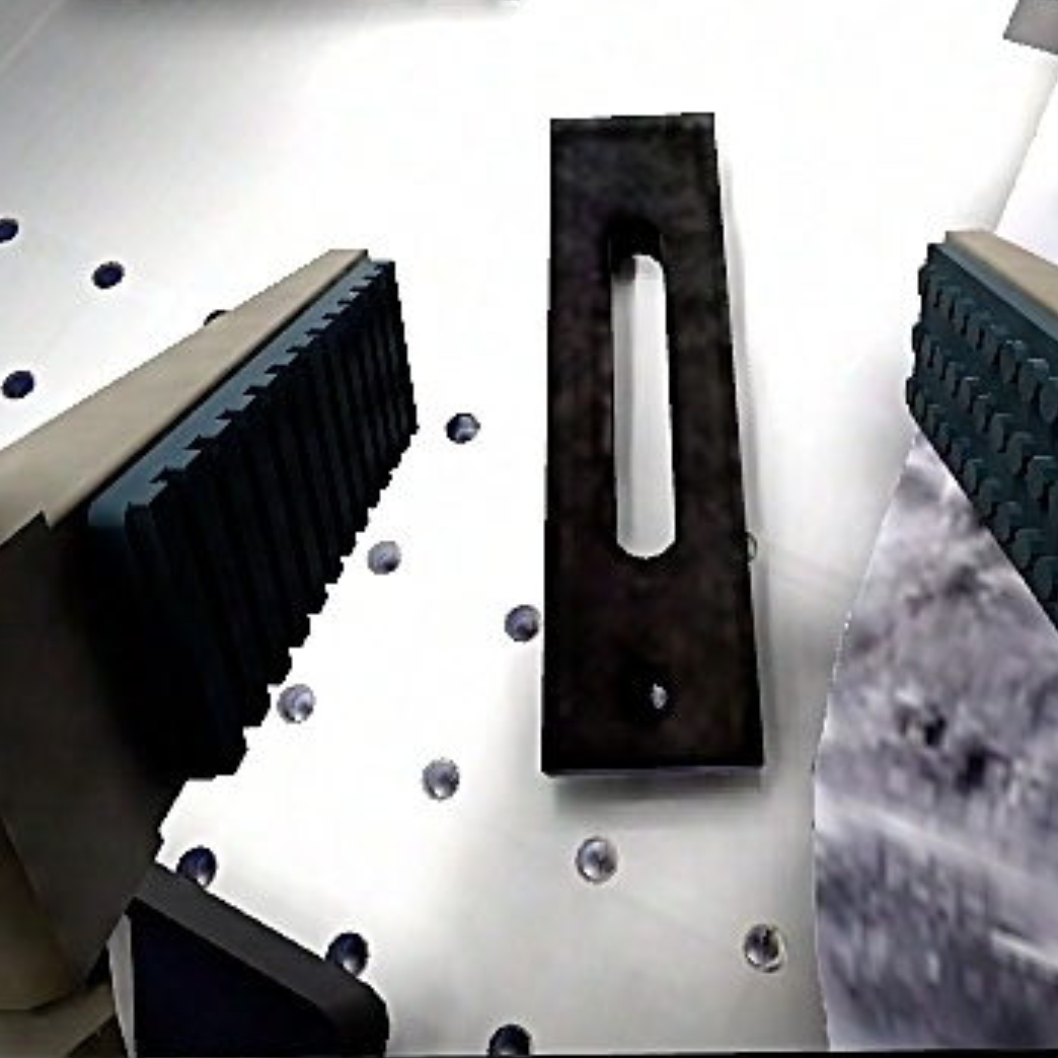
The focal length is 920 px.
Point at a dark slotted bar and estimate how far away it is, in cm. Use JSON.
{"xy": [639, 196], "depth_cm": 16.0}
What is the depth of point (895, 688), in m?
0.133
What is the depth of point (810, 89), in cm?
18.2
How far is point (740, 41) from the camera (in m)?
0.188
